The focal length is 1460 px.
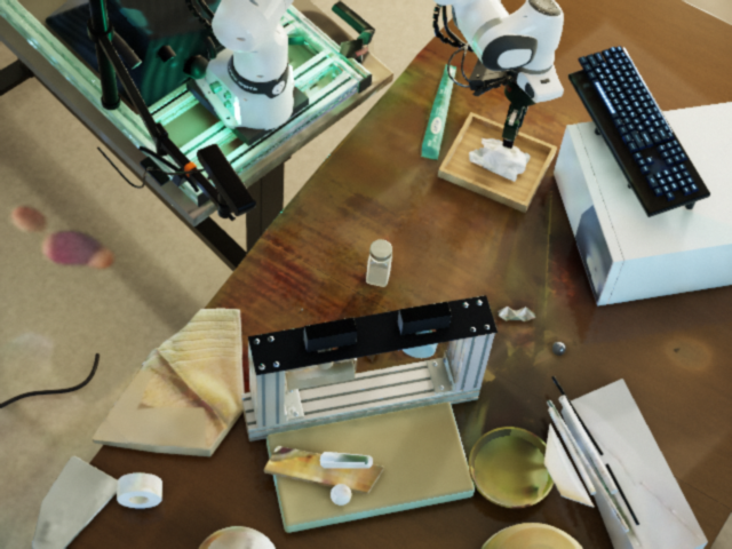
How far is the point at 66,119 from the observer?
158.96 inches

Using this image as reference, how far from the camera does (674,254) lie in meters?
2.807

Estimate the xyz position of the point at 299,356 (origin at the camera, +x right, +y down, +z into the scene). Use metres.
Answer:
(-0.116, 0.142, 2.531)

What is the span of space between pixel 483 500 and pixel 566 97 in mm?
972

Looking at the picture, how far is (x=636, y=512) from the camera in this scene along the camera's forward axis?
260.3 centimetres

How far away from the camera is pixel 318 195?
303.2 cm

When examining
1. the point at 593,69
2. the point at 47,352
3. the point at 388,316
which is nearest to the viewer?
the point at 388,316

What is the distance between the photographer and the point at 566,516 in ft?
8.828

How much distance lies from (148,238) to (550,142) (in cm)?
122.1

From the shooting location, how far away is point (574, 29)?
3.301 metres

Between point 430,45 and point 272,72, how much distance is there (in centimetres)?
46.6

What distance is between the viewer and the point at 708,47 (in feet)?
10.806

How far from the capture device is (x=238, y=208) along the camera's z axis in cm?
253.1

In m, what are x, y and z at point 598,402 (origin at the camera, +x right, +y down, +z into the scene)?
(0.441, 0.241, 2.768)

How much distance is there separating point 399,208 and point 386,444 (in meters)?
0.551

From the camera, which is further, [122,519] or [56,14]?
[56,14]

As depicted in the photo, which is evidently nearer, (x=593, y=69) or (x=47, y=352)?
(x=593, y=69)

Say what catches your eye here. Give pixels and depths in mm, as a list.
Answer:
- chopping board (422, 443): 2714 mm
- green flat strip (440, 112): 3147 mm
- black backlit keyboard (604, 100): 2908 mm
- shallow round dish (512, 482): 2717 mm
